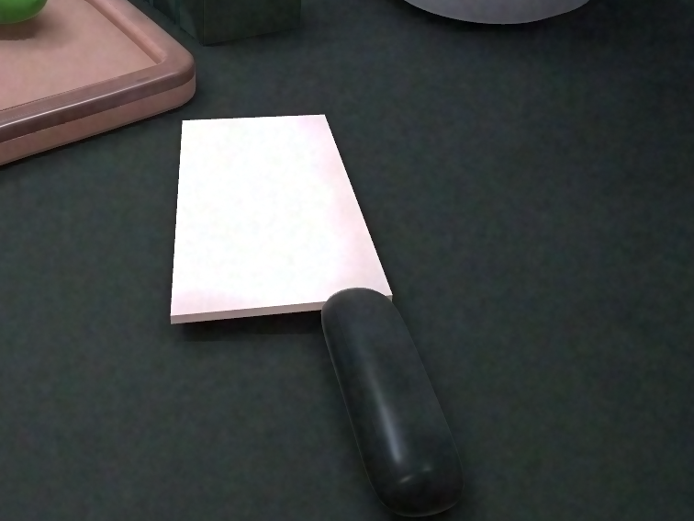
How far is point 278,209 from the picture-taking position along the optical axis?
26.7 centimetres

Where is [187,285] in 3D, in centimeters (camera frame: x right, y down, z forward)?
(-3.9, 0.6, 23.6)

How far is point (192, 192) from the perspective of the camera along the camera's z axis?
274 mm

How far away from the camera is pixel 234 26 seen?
14.40 inches

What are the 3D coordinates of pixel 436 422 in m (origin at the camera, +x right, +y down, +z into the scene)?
(0.018, 0.033, 0.197)

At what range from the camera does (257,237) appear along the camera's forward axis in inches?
10.04

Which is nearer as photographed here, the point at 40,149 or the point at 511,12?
the point at 40,149

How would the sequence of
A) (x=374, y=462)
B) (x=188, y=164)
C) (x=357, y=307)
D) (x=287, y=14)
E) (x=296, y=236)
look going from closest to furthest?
1. (x=374, y=462)
2. (x=357, y=307)
3. (x=296, y=236)
4. (x=188, y=164)
5. (x=287, y=14)

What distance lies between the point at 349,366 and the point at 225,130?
0.400 ft

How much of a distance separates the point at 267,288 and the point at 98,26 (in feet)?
0.54

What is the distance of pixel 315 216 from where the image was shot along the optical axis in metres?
0.27

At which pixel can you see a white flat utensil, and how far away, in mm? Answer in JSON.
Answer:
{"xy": [286, 198], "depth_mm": 272}

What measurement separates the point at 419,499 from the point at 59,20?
24.4cm

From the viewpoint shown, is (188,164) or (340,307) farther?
(188,164)

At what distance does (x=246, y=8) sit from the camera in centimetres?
36.4

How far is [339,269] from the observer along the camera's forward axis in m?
0.24

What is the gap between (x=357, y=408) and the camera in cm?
20.1

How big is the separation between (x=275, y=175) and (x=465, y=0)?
139 mm
